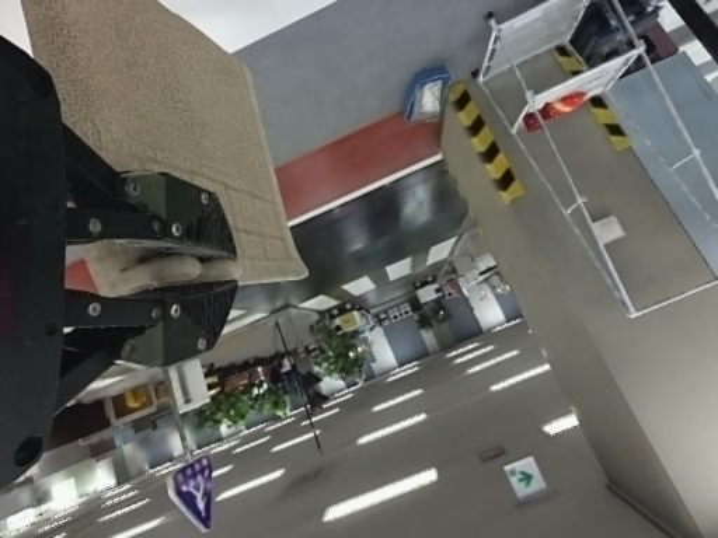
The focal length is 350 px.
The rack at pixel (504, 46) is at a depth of 1649 millimeters.
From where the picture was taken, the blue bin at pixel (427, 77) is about 1831 millimeters away.
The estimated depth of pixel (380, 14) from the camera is 1446 millimeters.
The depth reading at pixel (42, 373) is 67 millimeters.
